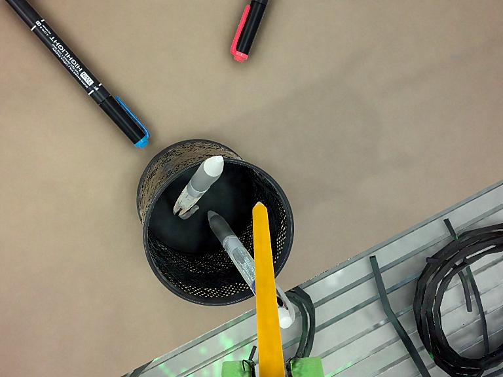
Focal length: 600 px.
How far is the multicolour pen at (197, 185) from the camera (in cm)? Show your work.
Actual size ≈ 1.1 cm
Edges: (190, 180), (206, 191)
Apparent size = √((206 − 190)² + (191 − 180)²) = 19 px
Distance from the camera = focal length × actual size / apparent size = 600 × 1.1 / 19 = 34.7 cm
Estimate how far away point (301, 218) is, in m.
0.438
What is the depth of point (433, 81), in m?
0.442
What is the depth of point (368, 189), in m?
0.446
